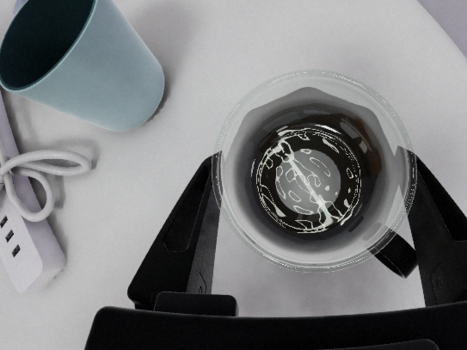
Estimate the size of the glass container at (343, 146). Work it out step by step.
Physical size ≈ 7.4 cm
Edge pixels: (211, 173), (417, 173)
Apparent size = 417 - 211 = 206 px
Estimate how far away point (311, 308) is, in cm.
19.1
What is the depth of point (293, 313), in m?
0.191
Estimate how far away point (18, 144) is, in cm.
21.2
